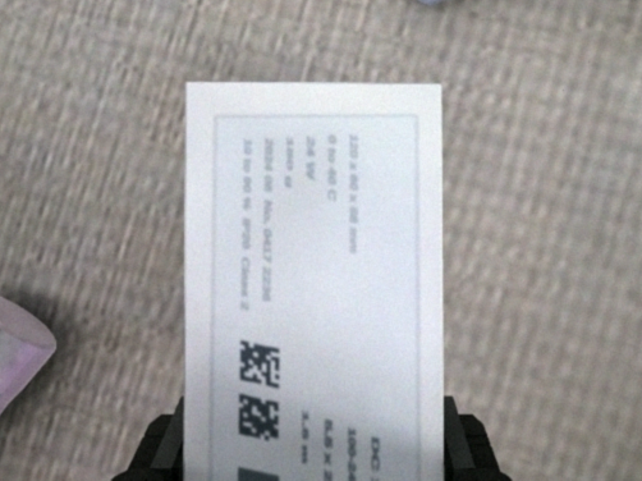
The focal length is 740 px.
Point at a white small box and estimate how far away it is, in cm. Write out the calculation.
Pixel: (281, 293)
Opposite edges: (184, 281), (442, 281)
Size in pixels = 442 - 184 = 258 px
True size ≈ 6.1 cm
Depth = focal length × true size / size in pixels = 740 × 6.1 / 258 = 17.5 cm
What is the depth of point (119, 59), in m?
0.353
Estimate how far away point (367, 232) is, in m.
0.176
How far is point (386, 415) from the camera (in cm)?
17.3
